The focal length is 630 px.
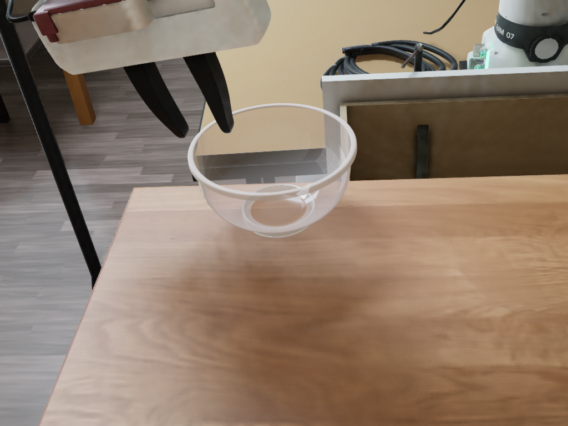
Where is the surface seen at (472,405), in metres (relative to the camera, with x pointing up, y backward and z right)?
(-0.140, -0.457, 0.137)

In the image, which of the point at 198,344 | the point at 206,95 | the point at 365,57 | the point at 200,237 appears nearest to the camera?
the point at 198,344

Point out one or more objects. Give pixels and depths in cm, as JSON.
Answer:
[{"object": "clear plastic bowl", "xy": [283, 143], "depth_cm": 67.6}]

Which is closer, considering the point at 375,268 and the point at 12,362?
the point at 375,268

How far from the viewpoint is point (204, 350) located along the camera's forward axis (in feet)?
1.692

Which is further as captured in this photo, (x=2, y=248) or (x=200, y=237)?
(x=2, y=248)

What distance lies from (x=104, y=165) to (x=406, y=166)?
1.655 m

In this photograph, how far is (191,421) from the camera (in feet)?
1.525

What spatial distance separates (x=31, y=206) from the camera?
7.318 feet

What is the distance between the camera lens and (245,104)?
115.1cm

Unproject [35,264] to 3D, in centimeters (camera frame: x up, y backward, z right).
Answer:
(-16.4, -198.5, -78.4)

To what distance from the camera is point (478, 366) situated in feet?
1.583

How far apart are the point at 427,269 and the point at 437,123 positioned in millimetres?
440

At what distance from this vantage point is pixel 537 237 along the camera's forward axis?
0.590 m

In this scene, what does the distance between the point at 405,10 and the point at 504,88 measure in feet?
1.728

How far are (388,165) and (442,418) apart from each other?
1.972ft

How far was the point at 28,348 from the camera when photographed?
5.632ft

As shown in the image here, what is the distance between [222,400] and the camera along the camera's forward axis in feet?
1.564
